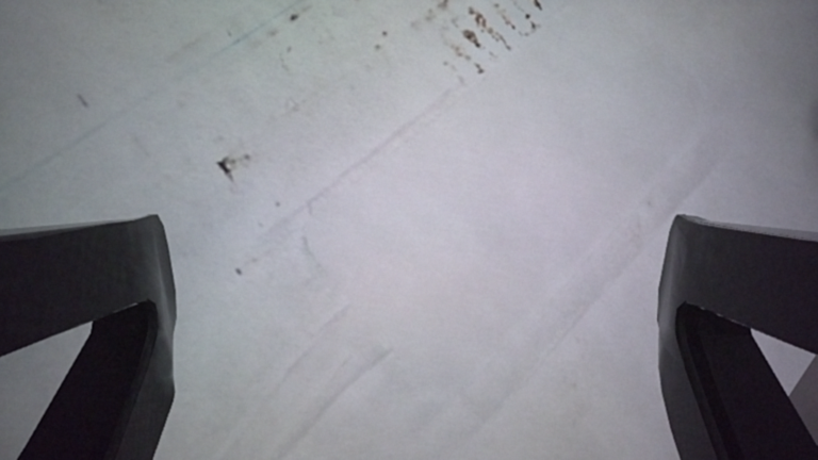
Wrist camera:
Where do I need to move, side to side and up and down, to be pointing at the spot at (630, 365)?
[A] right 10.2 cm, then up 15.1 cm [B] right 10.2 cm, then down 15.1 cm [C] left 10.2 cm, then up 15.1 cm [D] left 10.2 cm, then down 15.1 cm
B
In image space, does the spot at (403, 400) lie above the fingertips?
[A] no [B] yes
A
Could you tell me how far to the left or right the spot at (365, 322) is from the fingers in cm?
Left 1.8 cm
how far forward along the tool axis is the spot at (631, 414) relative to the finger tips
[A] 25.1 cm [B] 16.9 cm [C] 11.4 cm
B
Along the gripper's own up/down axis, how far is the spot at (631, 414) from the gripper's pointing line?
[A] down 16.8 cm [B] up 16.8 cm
A
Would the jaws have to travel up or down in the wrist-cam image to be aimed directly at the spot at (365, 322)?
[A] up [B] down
B
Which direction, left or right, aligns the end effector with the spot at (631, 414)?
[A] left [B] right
B
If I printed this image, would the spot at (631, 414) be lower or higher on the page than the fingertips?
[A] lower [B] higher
A
